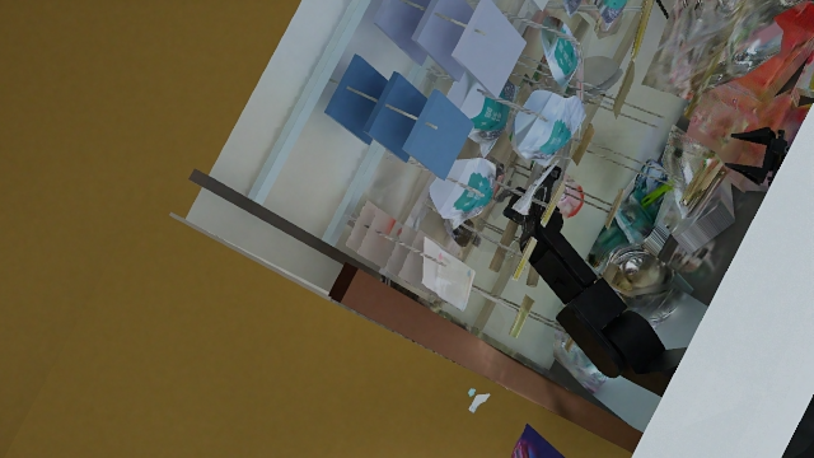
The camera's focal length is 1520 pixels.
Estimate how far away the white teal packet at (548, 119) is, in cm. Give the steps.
Actual size: about 12.6 cm
Edge pixels: (523, 156), (563, 98)
Size in the image = sqrt((563 - 523)^2 + (156 - 98)^2) = 70 px
Distance from the camera = focal length * actual size / size in the image = 1520 * 12.6 / 70 = 273.6 cm
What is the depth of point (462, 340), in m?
2.668
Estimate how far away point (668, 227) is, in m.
3.854
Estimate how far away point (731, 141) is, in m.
3.951
